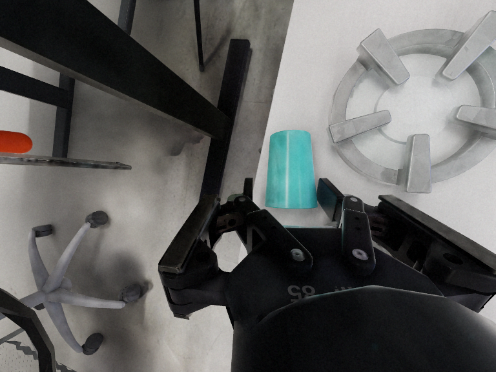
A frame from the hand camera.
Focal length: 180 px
Is the target, the spot at pixel (383, 22), left or right of where the fingers are?
Answer:
Right.
how much further does the gripper need to advance to be level with the spot at pixel (484, 11)
Report lengths in centimeters. Don't use digits.
Answer:
Four centimetres.
tcp to the spot at pixel (411, 21) along the approach axis, how far
Report lengths in centimeters. Don't use digits.
Answer:
Six centimetres.
Would the gripper have to move left or right to meet the spot at pixel (484, 11)?
Answer:
Right.
How much reach is still needed along the approach axis to get level with the spot at pixel (383, 22)? Report lengths in centimeters. Don't use digits.
Answer:
Six centimetres.
lateral/vertical alignment correction for the spot at pixel (411, 21)
Report lengths in centimeters. Don't use digits.
Answer:
Eleven centimetres right, fourteen centimetres up.
